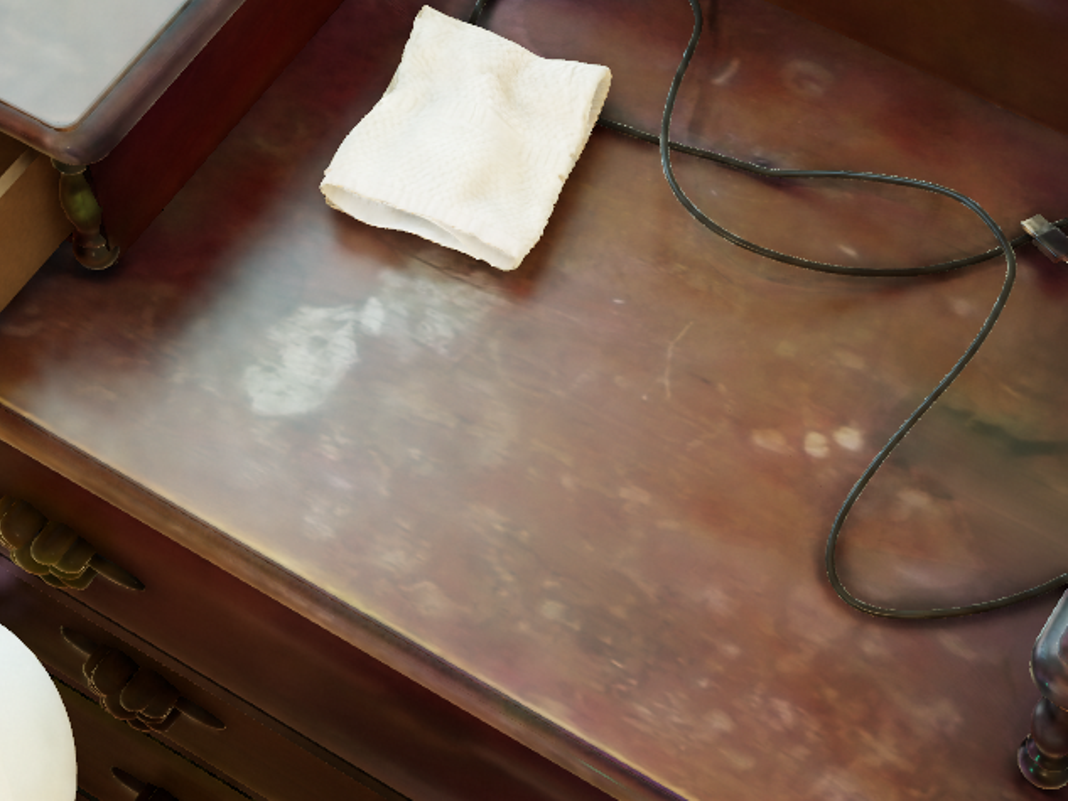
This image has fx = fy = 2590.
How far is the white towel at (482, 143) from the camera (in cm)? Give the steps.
Real span ≈ 11.0 cm
Edges: (383, 97), (564, 181)
Span in the image = √((564 − 383)² + (181 − 97)²) = 200 px
Distance = focal length × real span / span in the image = 2590 × 11.0 / 200 = 142.4 cm
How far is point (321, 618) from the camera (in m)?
1.277
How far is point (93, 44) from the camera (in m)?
1.323
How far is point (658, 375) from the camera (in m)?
1.339
